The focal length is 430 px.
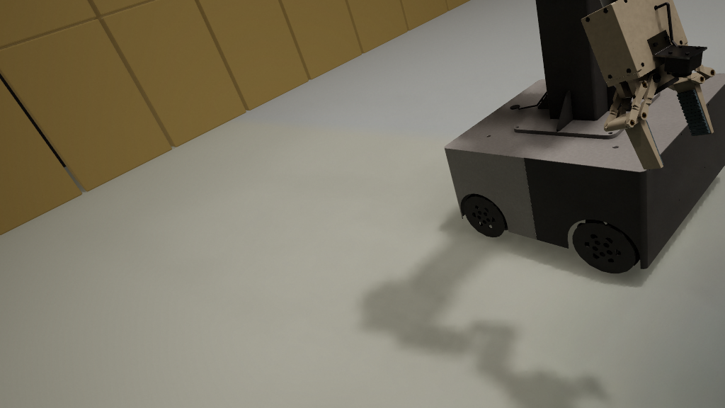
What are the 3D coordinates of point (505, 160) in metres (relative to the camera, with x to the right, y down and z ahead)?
(0.348, -0.106, 1.052)

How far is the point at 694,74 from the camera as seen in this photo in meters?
0.47

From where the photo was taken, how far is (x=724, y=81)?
3.328 feet

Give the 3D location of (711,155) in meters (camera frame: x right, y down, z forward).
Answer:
(0.846, -0.117, 1.044)

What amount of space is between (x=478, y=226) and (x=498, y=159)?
265mm

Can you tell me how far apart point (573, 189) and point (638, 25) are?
21.97 inches

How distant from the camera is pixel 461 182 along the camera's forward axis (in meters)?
1.22

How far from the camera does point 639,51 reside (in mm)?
444

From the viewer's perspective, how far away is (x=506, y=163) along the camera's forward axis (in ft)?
3.46

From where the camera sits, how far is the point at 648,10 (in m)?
0.45

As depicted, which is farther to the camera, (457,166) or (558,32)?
(457,166)

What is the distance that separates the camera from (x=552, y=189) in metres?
0.99

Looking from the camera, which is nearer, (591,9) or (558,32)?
(591,9)

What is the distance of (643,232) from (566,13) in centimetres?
49.8

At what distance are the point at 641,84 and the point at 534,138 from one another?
638 mm

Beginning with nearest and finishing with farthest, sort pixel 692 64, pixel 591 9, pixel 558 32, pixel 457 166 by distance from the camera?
pixel 692 64, pixel 591 9, pixel 558 32, pixel 457 166

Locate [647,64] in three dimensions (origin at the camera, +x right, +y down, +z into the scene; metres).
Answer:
(0.296, -0.145, 0.447)

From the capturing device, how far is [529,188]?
3.416 ft

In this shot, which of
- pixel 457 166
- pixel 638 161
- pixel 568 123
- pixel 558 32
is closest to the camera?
pixel 638 161

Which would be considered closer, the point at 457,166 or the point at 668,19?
the point at 668,19

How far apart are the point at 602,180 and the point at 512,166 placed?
0.21 meters

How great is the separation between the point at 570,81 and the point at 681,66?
63.4 centimetres

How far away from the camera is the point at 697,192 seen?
1.03 metres
